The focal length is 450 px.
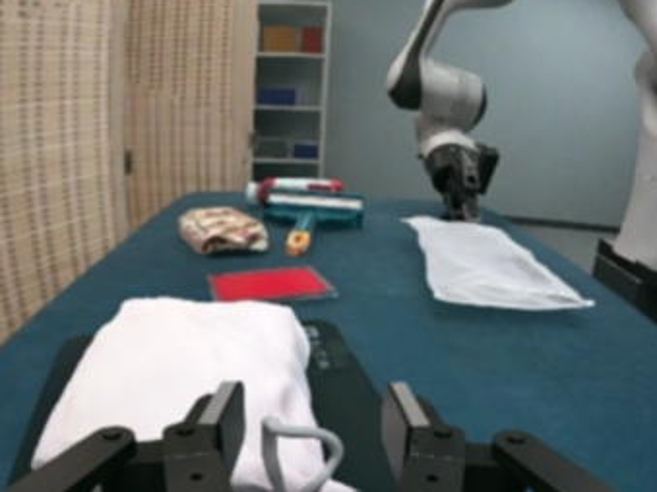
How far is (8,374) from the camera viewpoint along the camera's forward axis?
292mm

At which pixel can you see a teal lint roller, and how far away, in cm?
(351, 208), 75.3 cm

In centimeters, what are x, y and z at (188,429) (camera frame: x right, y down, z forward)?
(-3.5, 4.5, 10.2)

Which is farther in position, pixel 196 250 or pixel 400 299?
pixel 196 250

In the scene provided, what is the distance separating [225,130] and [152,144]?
187mm

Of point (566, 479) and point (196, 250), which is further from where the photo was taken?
point (196, 250)

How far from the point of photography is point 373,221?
818mm

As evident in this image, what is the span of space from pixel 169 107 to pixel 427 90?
61.4 cm

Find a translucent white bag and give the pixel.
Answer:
(483, 266)

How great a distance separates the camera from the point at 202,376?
230 millimetres

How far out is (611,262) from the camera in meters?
0.69

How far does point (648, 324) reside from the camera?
17.64 inches

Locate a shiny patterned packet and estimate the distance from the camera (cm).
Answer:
(243, 233), 60.5 cm

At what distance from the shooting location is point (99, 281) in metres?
0.49

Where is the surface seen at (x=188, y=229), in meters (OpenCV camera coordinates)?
(-0.199, -0.025, 0.630)

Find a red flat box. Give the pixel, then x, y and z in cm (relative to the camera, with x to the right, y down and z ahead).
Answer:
[249,285], at (-8.5, 4.2, 47.8)

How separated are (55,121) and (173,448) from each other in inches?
24.24

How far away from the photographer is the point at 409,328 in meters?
0.42

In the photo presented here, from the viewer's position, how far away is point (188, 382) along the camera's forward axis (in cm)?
22.7

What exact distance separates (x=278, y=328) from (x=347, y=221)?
421mm
